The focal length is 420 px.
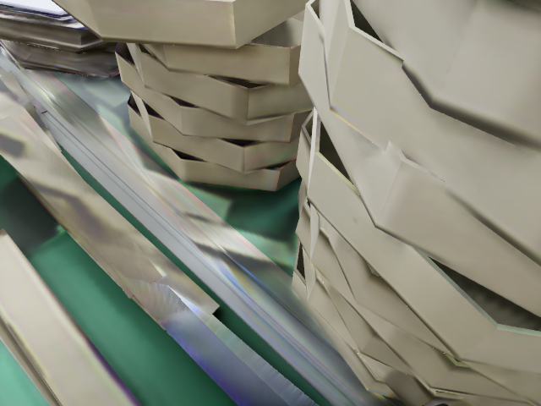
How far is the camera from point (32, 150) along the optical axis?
23.19 inches

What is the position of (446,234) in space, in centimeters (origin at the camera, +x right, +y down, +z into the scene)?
(9.1, 1.6, 21.9)

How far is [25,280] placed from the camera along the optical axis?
1.574 feet

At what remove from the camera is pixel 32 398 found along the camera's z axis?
1.452ft

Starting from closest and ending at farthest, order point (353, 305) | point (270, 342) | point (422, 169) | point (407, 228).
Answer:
point (422, 169)
point (407, 228)
point (353, 305)
point (270, 342)

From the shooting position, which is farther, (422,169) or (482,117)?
(422,169)

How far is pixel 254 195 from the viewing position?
2.053 feet

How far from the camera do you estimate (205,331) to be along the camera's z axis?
1.558ft

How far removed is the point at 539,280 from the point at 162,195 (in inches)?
19.74

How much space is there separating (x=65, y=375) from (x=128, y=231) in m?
0.182

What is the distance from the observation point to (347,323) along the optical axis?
40.7 centimetres

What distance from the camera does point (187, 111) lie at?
0.524 metres

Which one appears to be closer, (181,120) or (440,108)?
(440,108)

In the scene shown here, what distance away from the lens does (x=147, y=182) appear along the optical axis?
62.7cm

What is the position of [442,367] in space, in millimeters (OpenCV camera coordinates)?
(126, 121, 311)

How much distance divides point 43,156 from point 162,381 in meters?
0.346

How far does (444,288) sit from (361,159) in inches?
3.35
